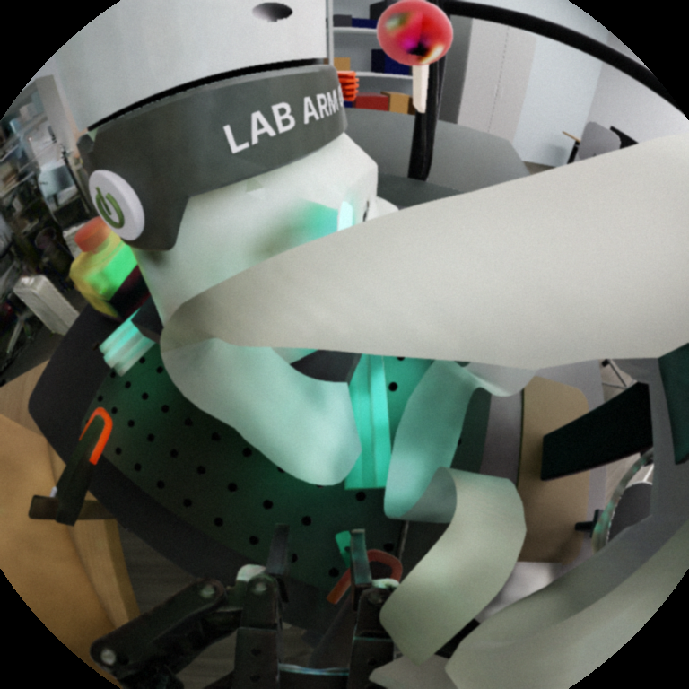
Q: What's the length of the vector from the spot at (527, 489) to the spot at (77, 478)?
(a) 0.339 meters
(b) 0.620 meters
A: (a) 0.339 meters
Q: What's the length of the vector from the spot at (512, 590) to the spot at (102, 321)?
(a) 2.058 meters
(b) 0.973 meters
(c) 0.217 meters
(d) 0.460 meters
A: (d) 0.460 meters
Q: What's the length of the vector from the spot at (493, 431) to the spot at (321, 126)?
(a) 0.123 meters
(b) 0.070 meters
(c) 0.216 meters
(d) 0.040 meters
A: (c) 0.216 meters
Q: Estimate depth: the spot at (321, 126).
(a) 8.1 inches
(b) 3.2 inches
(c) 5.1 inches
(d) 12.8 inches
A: (b) 3.2 inches
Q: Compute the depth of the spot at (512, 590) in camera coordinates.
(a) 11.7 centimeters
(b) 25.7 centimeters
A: (a) 11.7 centimeters
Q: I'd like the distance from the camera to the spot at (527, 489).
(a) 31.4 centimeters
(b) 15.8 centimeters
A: (b) 15.8 centimeters
